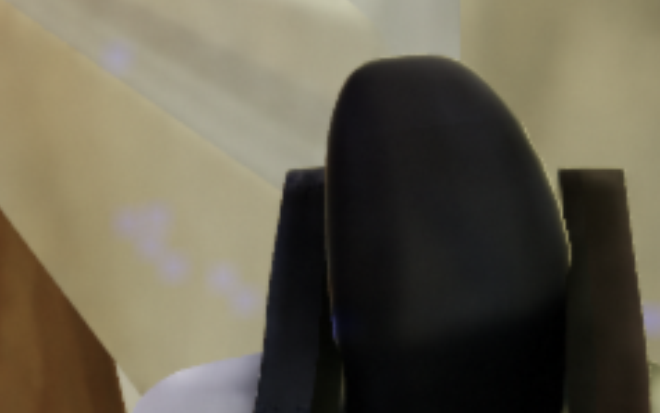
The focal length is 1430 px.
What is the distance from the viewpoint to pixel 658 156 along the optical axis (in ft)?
0.606

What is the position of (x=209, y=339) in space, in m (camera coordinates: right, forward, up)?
(-0.031, 0.384, -0.035)

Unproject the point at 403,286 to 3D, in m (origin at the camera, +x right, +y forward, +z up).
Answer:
(0.007, 0.130, -0.007)

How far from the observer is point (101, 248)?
485mm

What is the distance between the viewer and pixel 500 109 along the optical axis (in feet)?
0.456

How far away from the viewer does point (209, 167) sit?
36.5cm

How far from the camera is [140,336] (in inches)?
17.81

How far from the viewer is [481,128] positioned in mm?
136

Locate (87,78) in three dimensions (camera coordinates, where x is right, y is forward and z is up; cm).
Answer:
(-7.8, 47.3, 4.2)

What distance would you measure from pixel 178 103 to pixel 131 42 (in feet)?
0.205

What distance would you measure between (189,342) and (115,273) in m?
0.078

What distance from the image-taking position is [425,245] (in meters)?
0.131

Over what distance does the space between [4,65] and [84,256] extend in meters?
0.131

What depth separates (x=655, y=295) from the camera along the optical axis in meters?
0.190

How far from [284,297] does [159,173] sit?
274mm

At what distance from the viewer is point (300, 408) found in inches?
5.00
